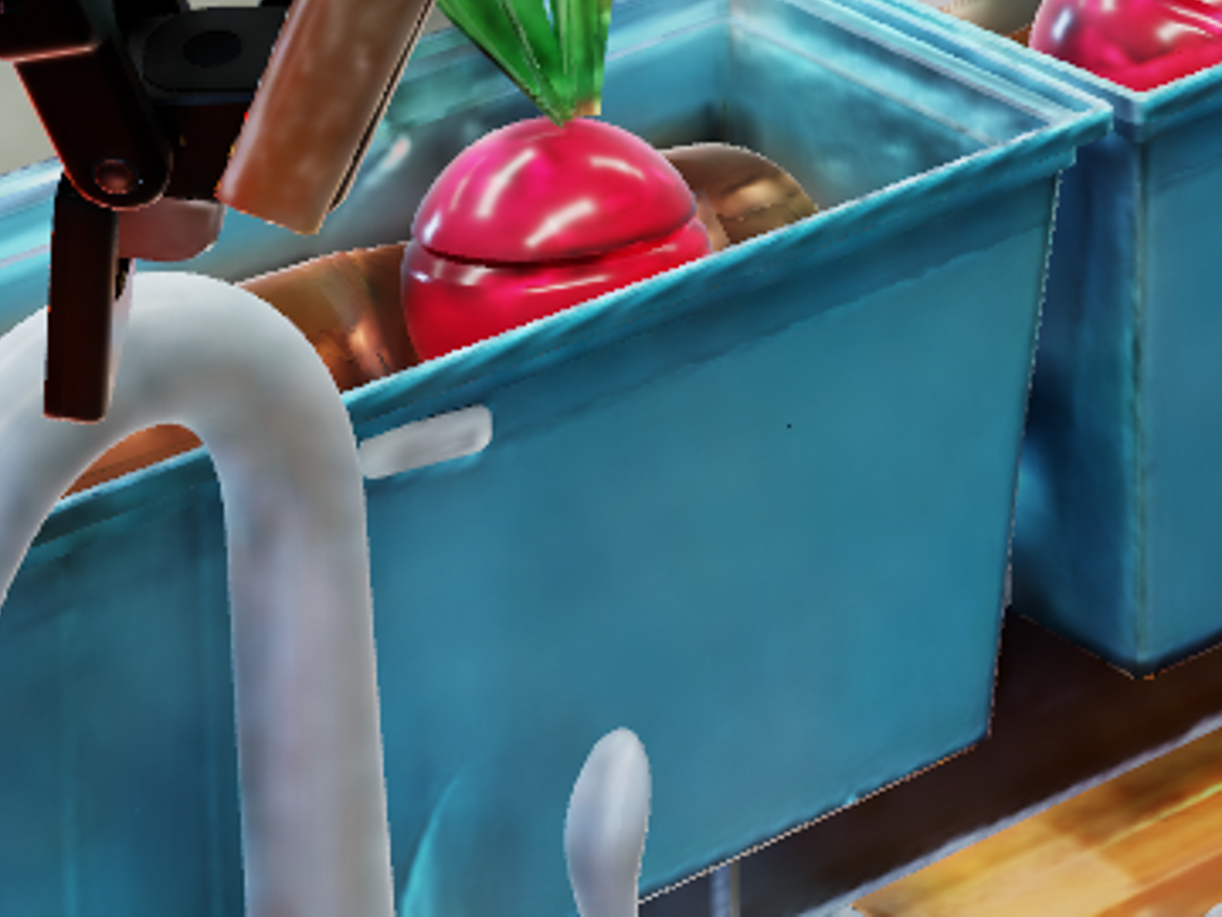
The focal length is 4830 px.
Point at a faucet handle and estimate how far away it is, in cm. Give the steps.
Position in the image: (609, 830)
Opposite edges: (566, 823), (647, 823)
Apparent size = 647 - 566 = 81 px
Actual size ≈ 1.3 cm
Depth = focal length * actual size / apparent size = 4830 * 1.3 / 81 = 77.5 cm
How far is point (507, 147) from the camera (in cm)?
78.7
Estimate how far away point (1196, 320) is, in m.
0.82
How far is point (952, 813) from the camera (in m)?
0.89
